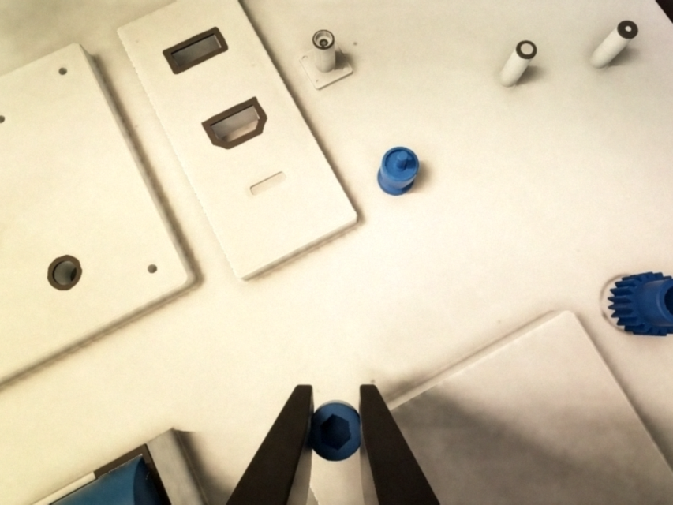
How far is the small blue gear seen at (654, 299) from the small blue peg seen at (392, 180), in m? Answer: Looks like 0.096 meters.
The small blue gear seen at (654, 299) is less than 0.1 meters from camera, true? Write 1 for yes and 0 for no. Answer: 0
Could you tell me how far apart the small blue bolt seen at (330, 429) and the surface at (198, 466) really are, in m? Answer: Somewhere around 0.074 meters.
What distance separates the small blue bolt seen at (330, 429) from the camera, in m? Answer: Roughly 0.101 meters from the viewpoint.
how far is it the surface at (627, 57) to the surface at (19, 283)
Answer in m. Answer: It's about 0.256 meters.
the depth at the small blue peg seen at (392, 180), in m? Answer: 0.148 meters.
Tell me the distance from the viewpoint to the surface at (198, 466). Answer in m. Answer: Close to 0.146 meters.
